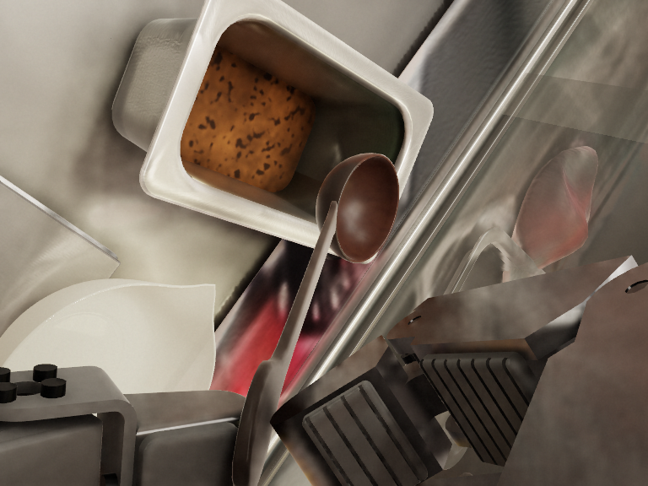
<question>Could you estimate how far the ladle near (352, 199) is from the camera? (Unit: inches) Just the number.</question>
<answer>11.6</answer>
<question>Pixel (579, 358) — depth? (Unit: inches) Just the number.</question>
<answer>2.9</answer>
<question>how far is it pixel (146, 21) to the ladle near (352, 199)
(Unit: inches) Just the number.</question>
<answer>7.4</answer>
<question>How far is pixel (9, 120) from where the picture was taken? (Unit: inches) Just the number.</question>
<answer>14.2</answer>
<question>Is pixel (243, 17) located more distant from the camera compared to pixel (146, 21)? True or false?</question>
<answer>False</answer>
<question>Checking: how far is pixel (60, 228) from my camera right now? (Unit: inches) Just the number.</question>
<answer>14.8</answer>
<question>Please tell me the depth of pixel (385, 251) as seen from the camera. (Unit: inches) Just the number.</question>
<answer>17.3</answer>
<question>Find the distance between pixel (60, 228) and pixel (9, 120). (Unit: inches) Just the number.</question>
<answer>2.5</answer>
